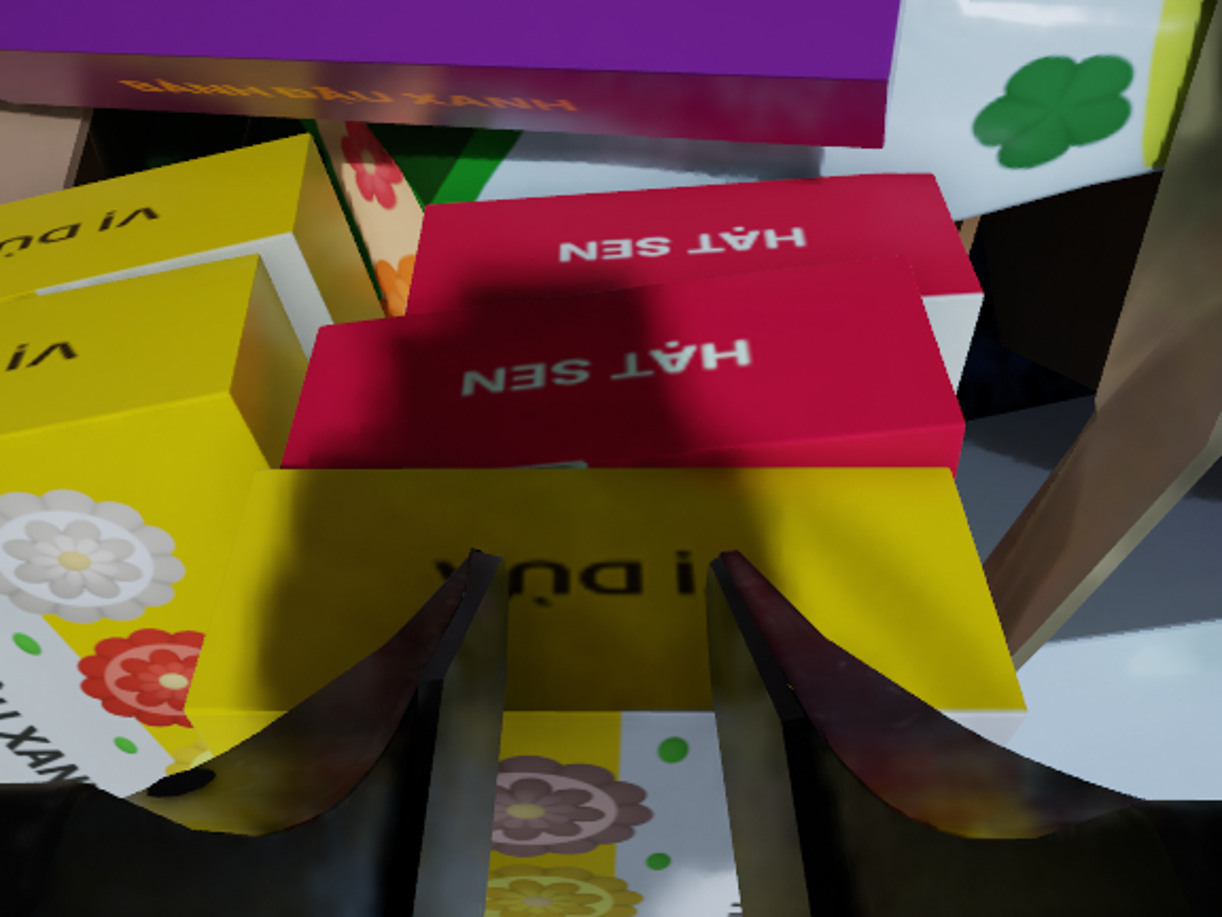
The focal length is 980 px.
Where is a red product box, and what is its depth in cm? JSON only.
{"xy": [798, 376], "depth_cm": 19.4}
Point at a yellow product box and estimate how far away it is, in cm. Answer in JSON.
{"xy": [189, 206], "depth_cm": 24.9}
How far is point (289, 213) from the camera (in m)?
0.237
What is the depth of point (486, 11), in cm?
18.0
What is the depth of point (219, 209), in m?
0.246
